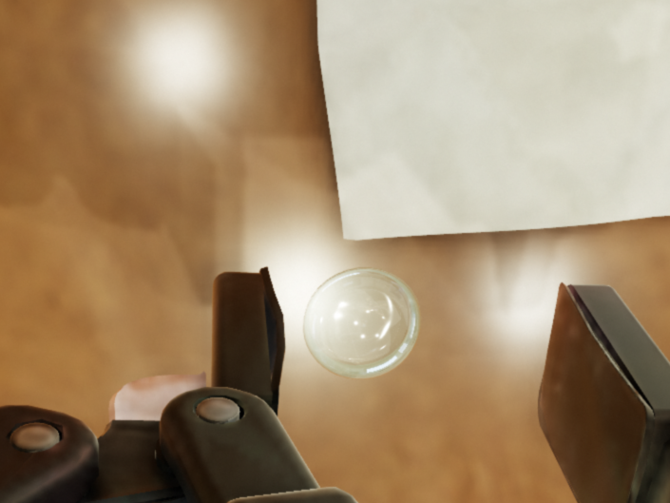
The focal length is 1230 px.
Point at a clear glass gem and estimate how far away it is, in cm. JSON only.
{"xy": [354, 305], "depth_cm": 18.1}
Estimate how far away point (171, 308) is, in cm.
18.9
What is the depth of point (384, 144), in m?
0.170
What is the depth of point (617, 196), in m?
0.178
